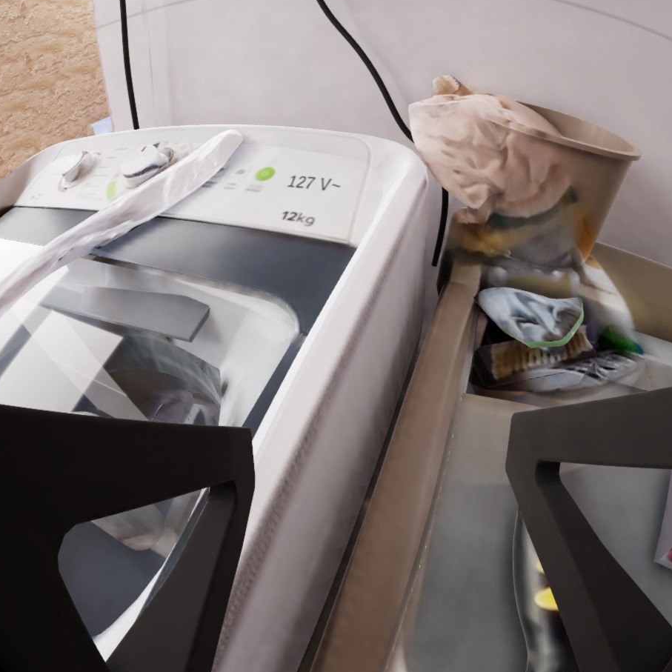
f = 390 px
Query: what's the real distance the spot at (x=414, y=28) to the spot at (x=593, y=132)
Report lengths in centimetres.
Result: My estimate is 21 cm.
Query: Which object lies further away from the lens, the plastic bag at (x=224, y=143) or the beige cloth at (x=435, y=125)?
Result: I think the plastic bag.
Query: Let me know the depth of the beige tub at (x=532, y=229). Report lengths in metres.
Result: It's 0.26 m away.
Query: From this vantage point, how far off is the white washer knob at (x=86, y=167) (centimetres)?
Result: I'd estimate 39 cm.
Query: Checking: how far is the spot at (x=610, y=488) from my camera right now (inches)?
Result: Depth: 7 in.
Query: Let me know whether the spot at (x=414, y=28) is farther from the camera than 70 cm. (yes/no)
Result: No.
